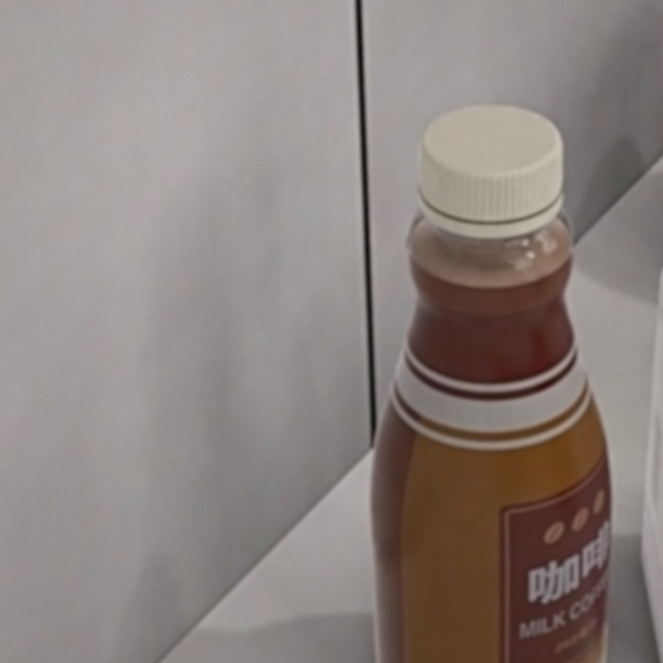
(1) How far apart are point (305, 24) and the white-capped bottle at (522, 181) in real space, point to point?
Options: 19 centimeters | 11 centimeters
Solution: 11 centimeters
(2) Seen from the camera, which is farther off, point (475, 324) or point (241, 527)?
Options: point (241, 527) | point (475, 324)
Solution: point (241, 527)
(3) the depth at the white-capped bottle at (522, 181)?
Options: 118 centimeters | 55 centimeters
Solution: 55 centimeters
